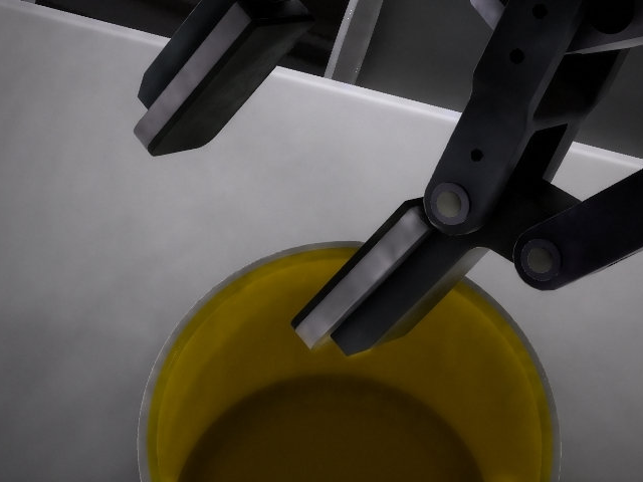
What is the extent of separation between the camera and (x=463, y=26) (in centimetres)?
79.6

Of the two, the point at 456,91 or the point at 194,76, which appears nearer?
the point at 194,76

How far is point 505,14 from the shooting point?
389 mm

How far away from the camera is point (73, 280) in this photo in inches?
21.75

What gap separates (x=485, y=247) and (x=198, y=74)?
0.065 meters

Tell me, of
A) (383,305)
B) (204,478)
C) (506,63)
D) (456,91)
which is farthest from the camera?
(456,91)

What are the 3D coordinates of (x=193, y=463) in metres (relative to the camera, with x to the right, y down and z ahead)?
(-0.030, 0.052, 0.530)

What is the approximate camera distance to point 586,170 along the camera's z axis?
56.7 cm

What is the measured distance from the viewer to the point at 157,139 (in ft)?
1.439

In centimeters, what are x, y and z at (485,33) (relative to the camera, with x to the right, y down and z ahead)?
(5.7, -7.2, 79.6)

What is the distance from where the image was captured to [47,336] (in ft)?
1.797

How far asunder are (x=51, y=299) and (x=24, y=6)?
7.8cm

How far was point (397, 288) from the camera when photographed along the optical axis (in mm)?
420

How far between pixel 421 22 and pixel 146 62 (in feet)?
0.785

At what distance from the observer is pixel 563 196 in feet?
1.353

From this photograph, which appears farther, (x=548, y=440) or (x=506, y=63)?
(x=548, y=440)

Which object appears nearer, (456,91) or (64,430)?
(64,430)

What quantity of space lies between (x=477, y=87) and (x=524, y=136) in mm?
12

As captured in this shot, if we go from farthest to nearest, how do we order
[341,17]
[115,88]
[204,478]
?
[341,17]
[115,88]
[204,478]

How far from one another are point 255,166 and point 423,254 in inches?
6.04

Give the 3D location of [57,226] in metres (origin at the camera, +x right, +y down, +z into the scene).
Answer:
(-0.064, -0.004, 0.557)

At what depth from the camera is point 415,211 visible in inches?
16.21
